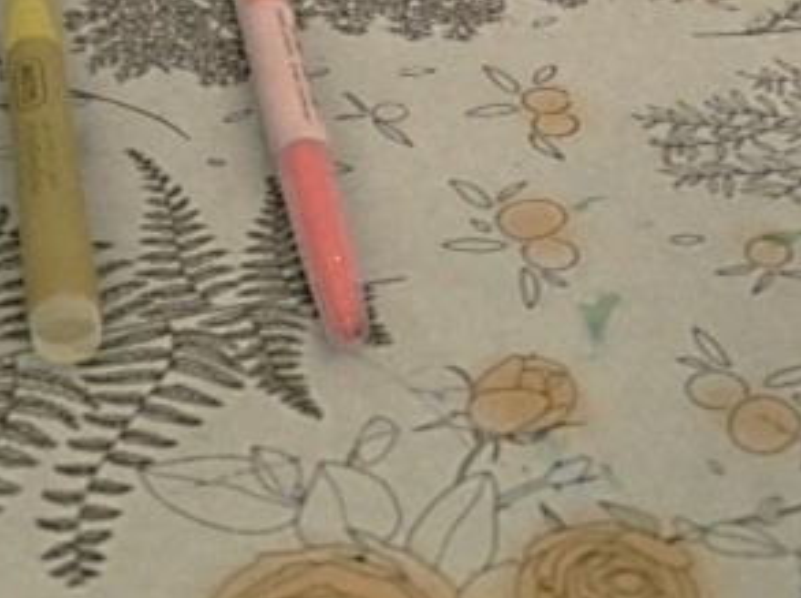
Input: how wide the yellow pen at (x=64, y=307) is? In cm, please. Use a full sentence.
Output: A grasp on the yellow pen at (x=64, y=307) requires a jaw opening of about 1.2 centimetres.
